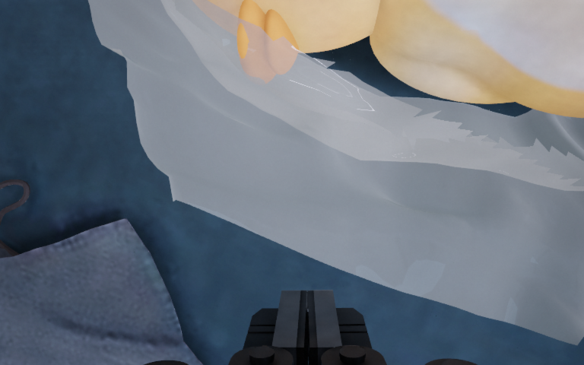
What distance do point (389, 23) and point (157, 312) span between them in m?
0.182

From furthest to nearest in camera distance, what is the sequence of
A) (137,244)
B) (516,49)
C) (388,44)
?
1. (137,244)
2. (388,44)
3. (516,49)

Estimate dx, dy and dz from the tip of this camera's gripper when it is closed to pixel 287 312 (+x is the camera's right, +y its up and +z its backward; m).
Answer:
(-0.005, 0.009, 0.013)

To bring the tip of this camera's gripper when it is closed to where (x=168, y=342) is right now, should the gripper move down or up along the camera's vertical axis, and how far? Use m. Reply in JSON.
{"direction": "down", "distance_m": 0.038}

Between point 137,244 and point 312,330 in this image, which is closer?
point 312,330

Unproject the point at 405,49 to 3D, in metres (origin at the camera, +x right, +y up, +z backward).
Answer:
(0.035, 0.040, -0.176)

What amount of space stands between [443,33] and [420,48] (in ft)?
0.037

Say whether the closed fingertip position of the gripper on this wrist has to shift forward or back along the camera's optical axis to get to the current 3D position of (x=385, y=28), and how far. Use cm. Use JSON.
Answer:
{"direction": "forward", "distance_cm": 2.2}

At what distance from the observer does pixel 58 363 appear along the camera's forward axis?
0.930 feet

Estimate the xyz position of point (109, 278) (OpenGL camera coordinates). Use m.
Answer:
(-0.087, -0.046, -0.274)

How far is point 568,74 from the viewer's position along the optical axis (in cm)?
15.1

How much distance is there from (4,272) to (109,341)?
0.059m

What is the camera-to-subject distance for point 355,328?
136 millimetres

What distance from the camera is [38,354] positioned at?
0.283m

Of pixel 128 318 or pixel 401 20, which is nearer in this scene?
pixel 401 20

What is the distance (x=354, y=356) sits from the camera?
10.7cm

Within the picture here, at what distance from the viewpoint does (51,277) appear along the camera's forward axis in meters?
0.274

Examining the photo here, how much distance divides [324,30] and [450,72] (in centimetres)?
4.6

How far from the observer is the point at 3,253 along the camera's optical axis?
281mm

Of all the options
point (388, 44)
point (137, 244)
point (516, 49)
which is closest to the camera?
point (516, 49)

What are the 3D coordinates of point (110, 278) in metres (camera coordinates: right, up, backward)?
(-0.086, -0.046, -0.274)

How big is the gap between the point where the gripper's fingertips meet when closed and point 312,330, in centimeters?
2.4

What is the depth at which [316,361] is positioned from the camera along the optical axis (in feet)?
0.385

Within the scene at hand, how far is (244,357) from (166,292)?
175mm

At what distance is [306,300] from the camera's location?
143 mm

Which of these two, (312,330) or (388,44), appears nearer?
(312,330)
